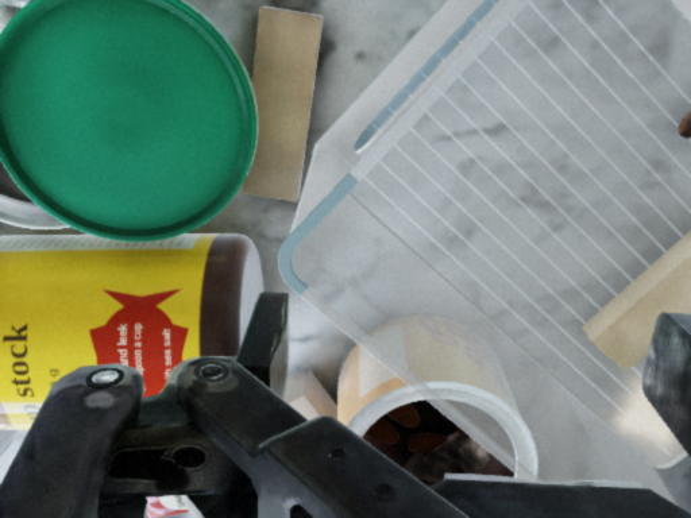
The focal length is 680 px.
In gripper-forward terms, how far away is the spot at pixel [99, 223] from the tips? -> about 0.070 m
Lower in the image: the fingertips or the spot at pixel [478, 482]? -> the spot at pixel [478, 482]
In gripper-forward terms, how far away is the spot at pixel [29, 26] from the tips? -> about 0.065 m
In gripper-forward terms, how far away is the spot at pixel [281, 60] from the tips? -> about 0.123 m
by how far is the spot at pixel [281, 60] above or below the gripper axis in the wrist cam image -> 0.049 m up
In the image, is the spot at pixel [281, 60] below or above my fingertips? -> above
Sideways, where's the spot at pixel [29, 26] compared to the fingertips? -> 0.126 m left
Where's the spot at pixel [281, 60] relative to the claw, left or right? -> left
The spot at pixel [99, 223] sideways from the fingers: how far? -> 0.115 m left
